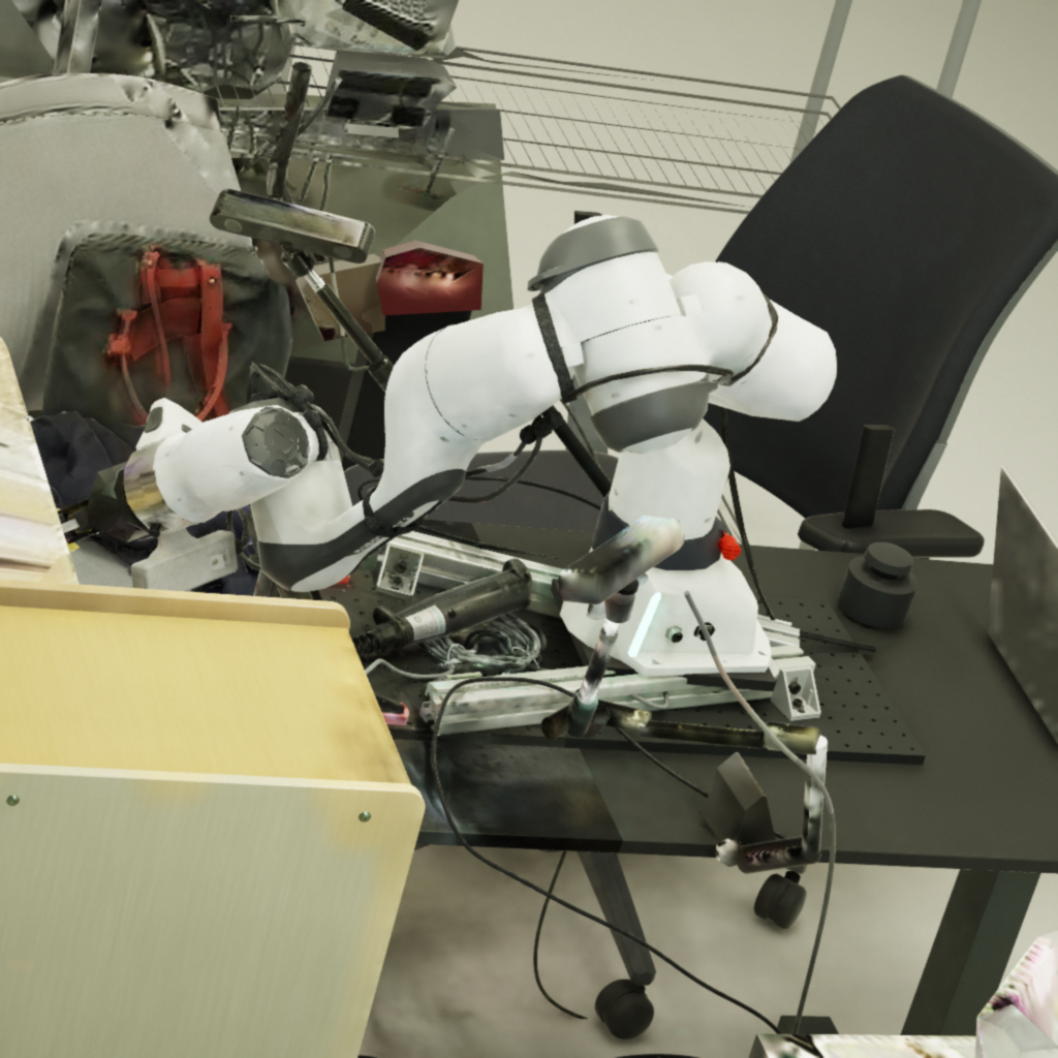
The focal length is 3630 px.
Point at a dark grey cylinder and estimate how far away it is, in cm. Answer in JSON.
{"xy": [883, 593], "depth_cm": 399.0}
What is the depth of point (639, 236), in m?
3.268
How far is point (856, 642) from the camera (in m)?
3.936
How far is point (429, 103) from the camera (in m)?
4.787
